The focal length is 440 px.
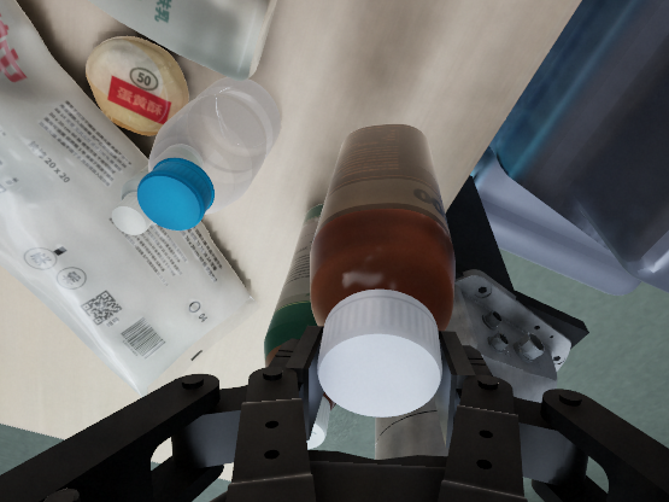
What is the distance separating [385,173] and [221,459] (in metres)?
0.131

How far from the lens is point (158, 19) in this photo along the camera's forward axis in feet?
0.981

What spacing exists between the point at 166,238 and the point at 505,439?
35.8 cm

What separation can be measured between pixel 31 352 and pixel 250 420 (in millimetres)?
593

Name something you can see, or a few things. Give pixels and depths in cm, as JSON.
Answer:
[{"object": "clear bottle", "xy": [233, 121], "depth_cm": 27.9}, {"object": "translucent bottle", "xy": [164, 4], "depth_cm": 29.3}]

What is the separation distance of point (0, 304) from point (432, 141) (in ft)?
1.625

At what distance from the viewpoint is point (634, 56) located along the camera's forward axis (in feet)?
1.487

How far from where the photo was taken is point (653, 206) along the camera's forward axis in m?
0.374

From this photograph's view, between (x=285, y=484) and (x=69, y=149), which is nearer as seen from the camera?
(x=285, y=484)

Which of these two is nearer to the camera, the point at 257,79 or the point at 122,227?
the point at 122,227

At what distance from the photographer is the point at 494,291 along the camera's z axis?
41.3 centimetres

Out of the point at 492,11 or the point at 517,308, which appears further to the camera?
the point at 517,308

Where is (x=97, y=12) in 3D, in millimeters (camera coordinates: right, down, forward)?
(-166, -167, 339)

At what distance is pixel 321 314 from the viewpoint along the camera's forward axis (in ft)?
0.512

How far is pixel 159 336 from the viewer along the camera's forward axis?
40.6 centimetres

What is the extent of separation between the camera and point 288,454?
72 millimetres

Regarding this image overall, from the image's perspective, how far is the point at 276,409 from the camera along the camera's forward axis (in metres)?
0.086

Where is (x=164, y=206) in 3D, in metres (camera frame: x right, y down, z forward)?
(-0.088, -0.022, 0.241)
